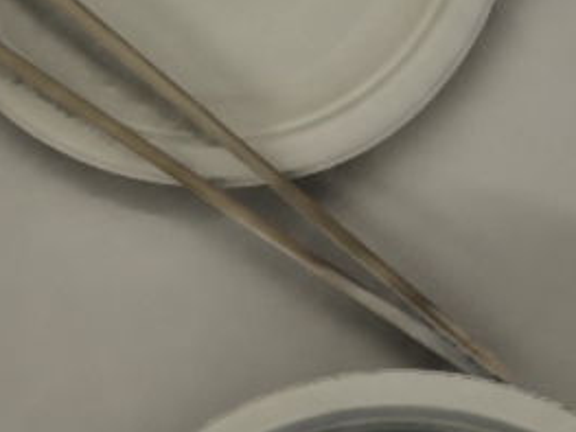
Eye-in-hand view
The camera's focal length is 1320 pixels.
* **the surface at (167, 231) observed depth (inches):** 13.3
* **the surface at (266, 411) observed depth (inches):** 10.8
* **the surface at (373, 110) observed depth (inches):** 12.5
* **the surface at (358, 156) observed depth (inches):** 13.2
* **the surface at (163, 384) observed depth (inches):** 13.3
